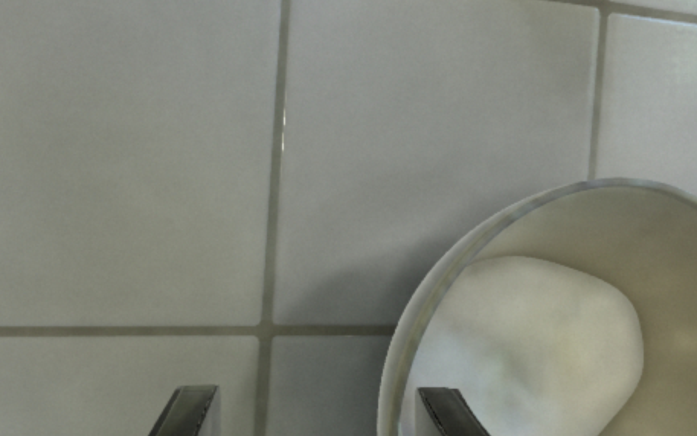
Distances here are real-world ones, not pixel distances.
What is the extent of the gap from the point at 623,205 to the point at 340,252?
8.1cm

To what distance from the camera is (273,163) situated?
21.8 cm

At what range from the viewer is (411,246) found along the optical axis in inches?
9.28

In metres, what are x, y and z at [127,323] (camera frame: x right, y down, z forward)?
(-0.063, 0.030, 0.207)

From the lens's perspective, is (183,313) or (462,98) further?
(462,98)

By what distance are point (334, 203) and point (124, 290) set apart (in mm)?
68

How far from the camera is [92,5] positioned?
0.645 feet

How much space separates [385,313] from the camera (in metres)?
0.235

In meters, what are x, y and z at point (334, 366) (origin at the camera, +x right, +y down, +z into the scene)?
(-0.004, 0.046, 0.230)

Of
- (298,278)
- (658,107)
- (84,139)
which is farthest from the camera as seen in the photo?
(658,107)

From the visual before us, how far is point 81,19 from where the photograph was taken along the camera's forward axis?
196 millimetres

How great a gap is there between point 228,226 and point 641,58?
6.12 inches

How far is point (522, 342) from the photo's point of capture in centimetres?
23.9

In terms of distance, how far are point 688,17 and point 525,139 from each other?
0.078 m

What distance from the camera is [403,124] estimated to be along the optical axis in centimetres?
23.2

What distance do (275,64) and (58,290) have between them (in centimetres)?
9.0

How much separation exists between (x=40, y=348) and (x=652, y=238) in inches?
6.95

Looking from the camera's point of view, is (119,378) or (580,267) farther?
(580,267)

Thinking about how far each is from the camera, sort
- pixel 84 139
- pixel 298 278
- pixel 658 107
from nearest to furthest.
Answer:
pixel 84 139
pixel 298 278
pixel 658 107

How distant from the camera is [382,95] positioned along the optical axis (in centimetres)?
22.8

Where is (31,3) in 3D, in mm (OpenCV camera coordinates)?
(-86, -58, 191)

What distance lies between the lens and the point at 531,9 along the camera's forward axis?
0.802ft
